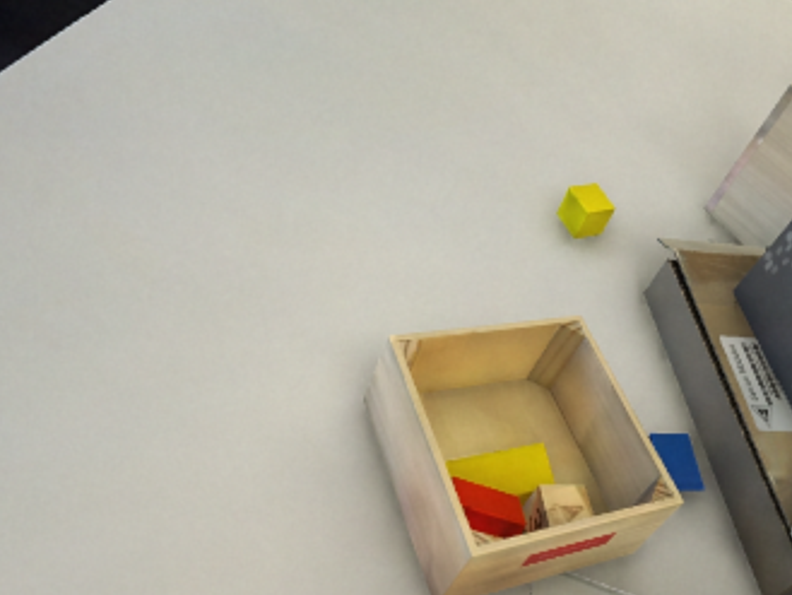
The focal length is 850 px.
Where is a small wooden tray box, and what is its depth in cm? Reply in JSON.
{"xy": [463, 376], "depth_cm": 53.0}
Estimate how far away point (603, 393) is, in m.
0.51
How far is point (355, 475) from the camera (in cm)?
47.7
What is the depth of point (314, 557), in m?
0.44
